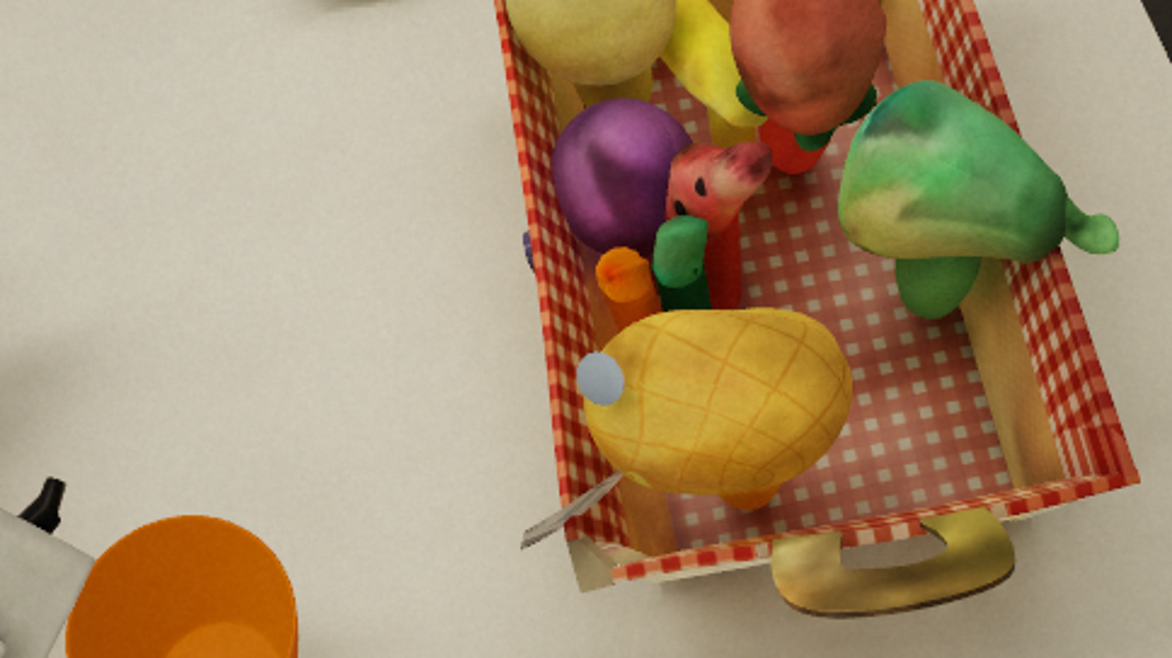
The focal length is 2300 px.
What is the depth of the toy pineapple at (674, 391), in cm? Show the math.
Actual span ≈ 6.2 cm
Edges: (661, 312), (692, 495)
Span in pixels = √((692 - 661)² + (495 - 312)²) = 186 px
Depth = focal length × actual span / span in pixels = 2300 × 6.2 / 186 = 76.7 cm
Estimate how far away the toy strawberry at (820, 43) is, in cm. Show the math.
Actual span ≈ 6.2 cm
Edges: (736, 88), (883, 10)
Span in pixels = √((883 - 736)² + (88 - 10)²) = 166 px
Depth = focal length × actual span / span in pixels = 2300 × 6.2 / 166 = 85.9 cm
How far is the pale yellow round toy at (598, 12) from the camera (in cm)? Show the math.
Actual span ≈ 6.0 cm
Edges: (509, 12), (674, 12)
Span in pixels = 674 - 509 = 165 px
Depth = focal length × actual span / span in pixels = 2300 × 6.0 / 165 = 83.6 cm
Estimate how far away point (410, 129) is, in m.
0.944
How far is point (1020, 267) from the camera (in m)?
0.823
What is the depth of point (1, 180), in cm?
93.7
